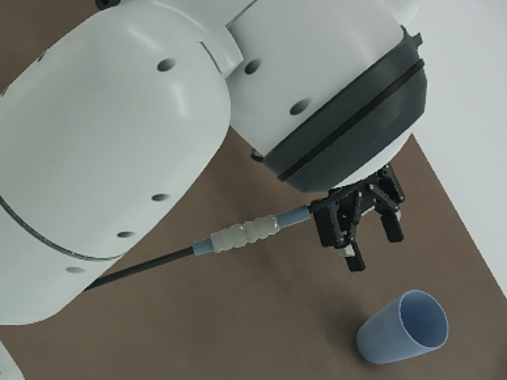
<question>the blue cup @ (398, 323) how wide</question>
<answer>The width across the blue cup @ (398, 323) works out to 7.3 cm.</answer>
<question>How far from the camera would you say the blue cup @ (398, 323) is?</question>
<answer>The blue cup @ (398, 323) lies at roughly 90.0 cm from the camera.</answer>
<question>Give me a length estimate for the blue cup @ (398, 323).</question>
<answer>Judging from the image, the blue cup @ (398, 323) is about 12.0 cm long.</answer>
